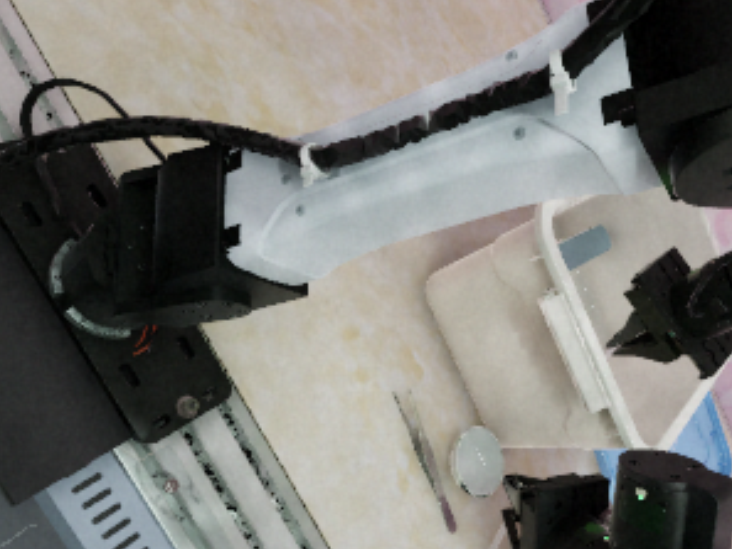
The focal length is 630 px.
### For my depth test, please say which of the white porcelain dish near <479, 446> and point <553, 321> is the farther object. Reply in plain English.
Looks like the white porcelain dish near <479, 446>.

### Find the depth of the metal tweezers near <430, 471>. I need it in cm. Reply in plain English.
The depth is 54.3 centimeters.

### What distance separates the metal tweezers near <430, 471> from point <235, 493> in cm? Reply in plain English.
Roughly 17.5 centimeters in a straight line.

### What's the camera's distance to point <235, 493> in cm? Reply in plain English.
Point <235, 493> sits about 45.0 centimeters away.

### The white porcelain dish near <479, 446> is how far from point <405, 247> in cm? Reply in plain English.
Looks like 20.6 centimeters.

### Identify whichever of point <664, 166> and point <410, 264> lies farther from the camera. Reply in plain English.
It's point <410, 264>.

